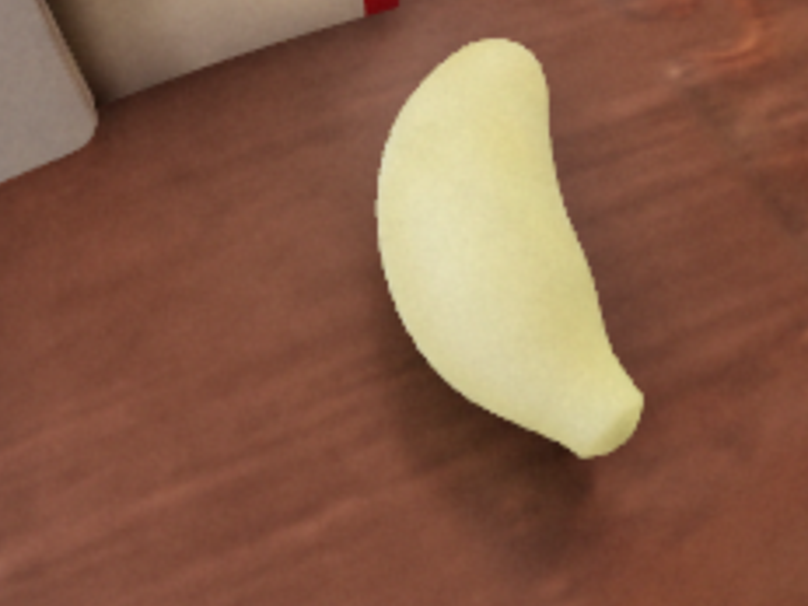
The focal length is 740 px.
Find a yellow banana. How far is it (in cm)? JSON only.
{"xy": [501, 246], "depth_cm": 10.9}
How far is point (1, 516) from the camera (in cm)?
11.6
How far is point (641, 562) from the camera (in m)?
0.120
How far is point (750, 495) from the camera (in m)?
0.126
